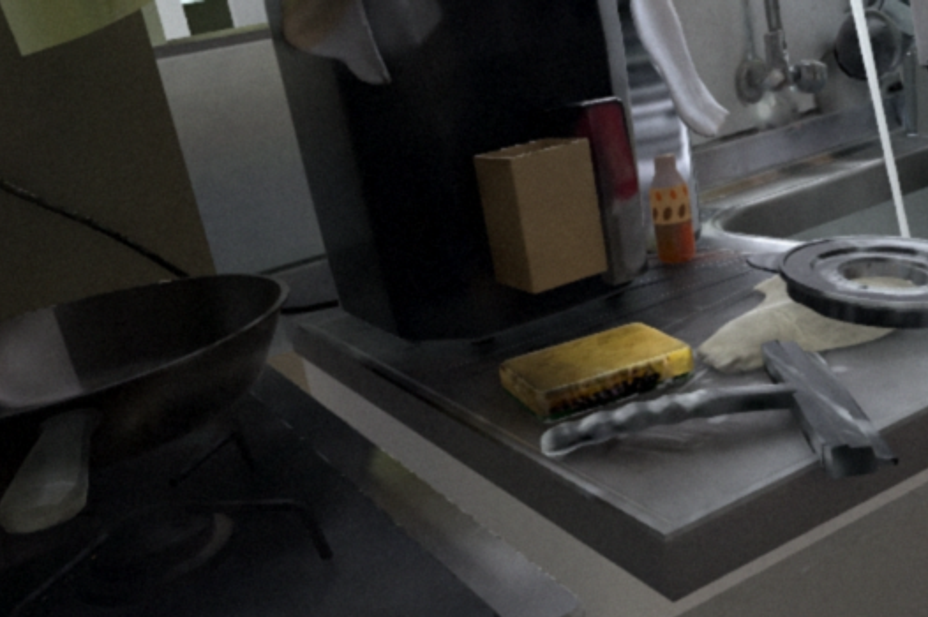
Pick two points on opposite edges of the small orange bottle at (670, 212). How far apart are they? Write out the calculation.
Real size ≈ 9.0 cm
Endpoints: (664, 155), (677, 262)
Apparent size = √((677 − 664)² + (262 − 155)²) = 108 px
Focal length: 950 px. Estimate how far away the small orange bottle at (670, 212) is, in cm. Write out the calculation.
Depth = focal length × real size ÷ apparent size = 950 × 9.0 ÷ 108 = 79.2 cm
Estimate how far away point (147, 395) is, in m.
0.506
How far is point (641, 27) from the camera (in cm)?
70.5
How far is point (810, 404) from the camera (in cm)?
45.9
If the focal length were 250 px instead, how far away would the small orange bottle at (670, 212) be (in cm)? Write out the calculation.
Depth = focal length × real size ÷ apparent size = 250 × 9.0 ÷ 108 = 20.8 cm
